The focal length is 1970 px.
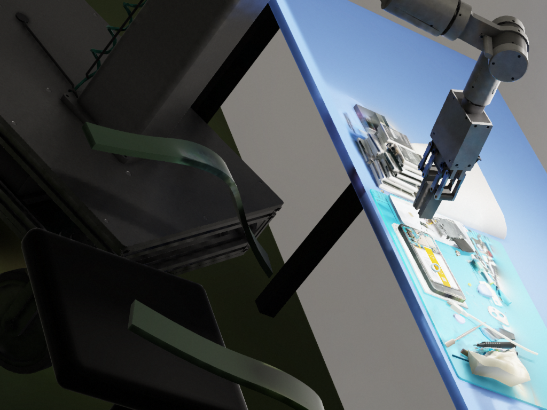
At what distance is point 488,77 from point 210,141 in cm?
86.3

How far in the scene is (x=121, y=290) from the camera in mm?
3126

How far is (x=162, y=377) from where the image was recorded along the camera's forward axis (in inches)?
118.32

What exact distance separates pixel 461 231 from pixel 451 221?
2.5 cm

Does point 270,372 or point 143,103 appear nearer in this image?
point 270,372

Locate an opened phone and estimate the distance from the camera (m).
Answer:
[445, 286], 3.110 m

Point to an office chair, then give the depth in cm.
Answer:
(132, 348), 301.5 cm

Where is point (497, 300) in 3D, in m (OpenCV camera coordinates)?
(0.365, 0.156, 3.212)

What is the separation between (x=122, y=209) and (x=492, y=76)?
710 millimetres

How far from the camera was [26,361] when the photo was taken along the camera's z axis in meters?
3.52

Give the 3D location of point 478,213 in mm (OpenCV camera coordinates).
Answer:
(353, 15, 3387)

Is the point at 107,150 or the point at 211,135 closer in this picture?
the point at 107,150

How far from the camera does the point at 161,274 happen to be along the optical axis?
323.9cm

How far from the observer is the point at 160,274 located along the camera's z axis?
3.24 metres

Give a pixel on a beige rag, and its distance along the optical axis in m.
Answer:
(499,364), 2.957 m

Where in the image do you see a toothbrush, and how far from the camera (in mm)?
(478, 269), 3249 mm

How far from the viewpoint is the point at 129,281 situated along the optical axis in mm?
3159

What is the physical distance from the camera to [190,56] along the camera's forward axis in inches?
134.74

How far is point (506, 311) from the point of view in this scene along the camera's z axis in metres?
3.21

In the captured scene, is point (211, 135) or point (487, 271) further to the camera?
point (211, 135)
